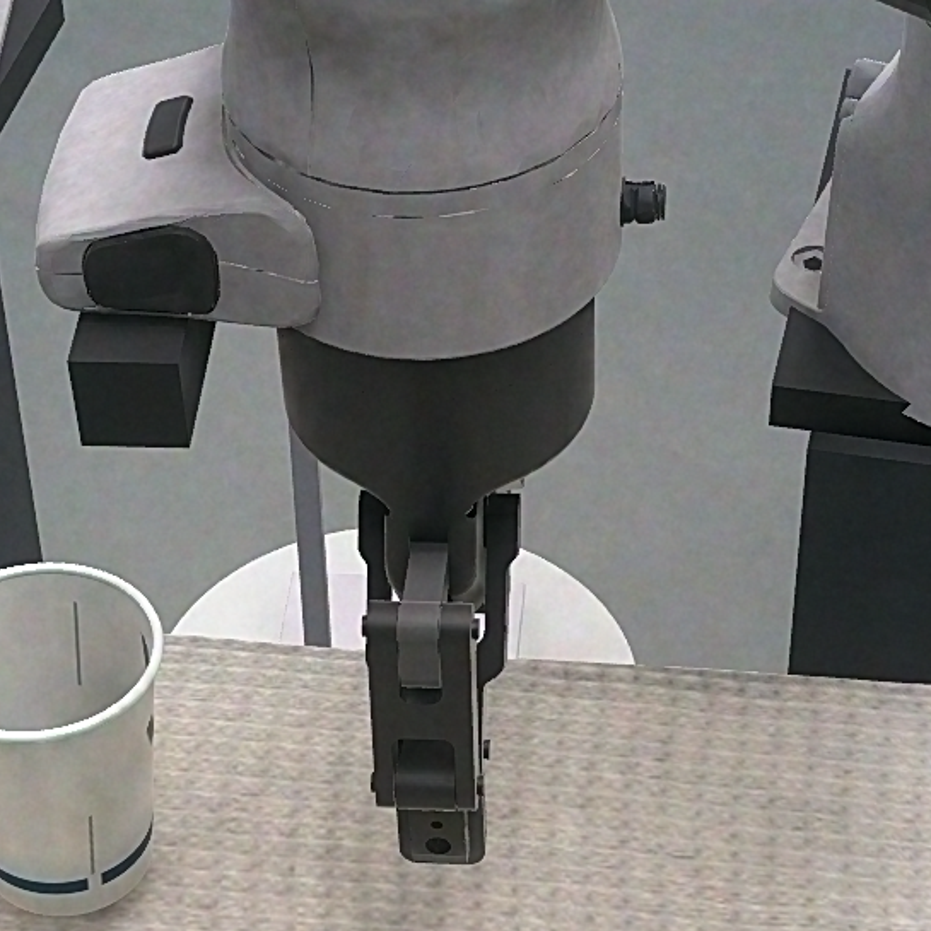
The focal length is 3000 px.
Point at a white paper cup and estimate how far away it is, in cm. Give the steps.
Location: (45, 827)
Endpoints: (22, 908), (42, 563)
Apparent size = √((42 − 22)² + (908 − 563)²) = 346 px
True size ≈ 10.5 cm
Distance = focal length × true size ÷ apparent size = 3000 × 10.5 ÷ 346 = 91.0 cm
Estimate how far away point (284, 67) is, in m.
0.623
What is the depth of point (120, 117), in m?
0.686
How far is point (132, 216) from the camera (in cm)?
65.6
